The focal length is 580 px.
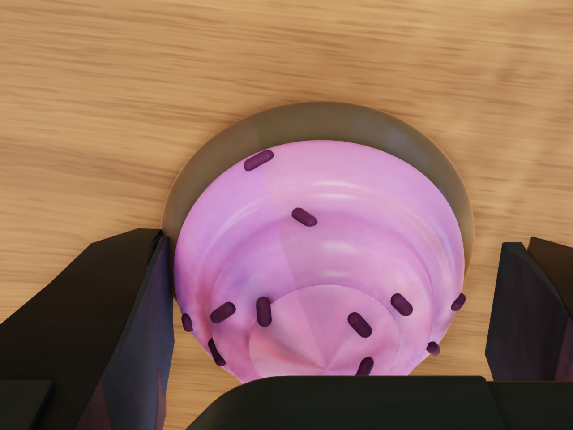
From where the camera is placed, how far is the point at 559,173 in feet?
0.380

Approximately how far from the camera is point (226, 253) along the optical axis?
7.9 cm

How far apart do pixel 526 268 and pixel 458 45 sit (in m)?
0.045

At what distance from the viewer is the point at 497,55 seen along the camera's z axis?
10.5 cm

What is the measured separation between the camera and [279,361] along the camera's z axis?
0.247ft

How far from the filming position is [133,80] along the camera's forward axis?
0.350 ft

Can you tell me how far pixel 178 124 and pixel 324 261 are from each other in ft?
0.168

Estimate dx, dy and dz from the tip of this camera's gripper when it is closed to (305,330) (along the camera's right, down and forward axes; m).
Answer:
(-0.005, 0.004, -0.023)

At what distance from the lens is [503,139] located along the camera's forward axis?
0.369ft

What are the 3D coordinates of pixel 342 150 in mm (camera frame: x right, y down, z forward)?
(8, -9, 78)

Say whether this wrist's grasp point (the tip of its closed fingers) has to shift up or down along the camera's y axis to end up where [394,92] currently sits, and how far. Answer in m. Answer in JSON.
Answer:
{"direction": "up", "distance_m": 0.033}

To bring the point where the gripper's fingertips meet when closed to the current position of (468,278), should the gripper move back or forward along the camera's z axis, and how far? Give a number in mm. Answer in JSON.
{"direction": "forward", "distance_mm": 32}

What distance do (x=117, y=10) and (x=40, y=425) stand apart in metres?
0.073

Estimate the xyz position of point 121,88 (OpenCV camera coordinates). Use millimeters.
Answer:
(-30, -23, 107)

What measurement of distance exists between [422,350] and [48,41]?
8.2 cm

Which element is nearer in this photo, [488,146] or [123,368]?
[123,368]

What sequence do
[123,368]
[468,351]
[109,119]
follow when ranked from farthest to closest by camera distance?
[468,351] → [109,119] → [123,368]

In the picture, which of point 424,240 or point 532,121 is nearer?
point 424,240

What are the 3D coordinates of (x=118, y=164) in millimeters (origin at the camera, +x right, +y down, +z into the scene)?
(-33, -10, 115)

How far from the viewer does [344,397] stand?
2.2 centimetres

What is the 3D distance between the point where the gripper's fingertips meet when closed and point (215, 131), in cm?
3.7

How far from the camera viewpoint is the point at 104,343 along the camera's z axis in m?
0.064

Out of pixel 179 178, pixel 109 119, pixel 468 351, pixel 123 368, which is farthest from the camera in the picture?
pixel 468 351

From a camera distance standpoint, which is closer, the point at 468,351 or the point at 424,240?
the point at 424,240

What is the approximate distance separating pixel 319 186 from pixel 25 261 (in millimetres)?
79

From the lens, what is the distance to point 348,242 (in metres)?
0.073

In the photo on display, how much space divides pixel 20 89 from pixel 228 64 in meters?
0.039
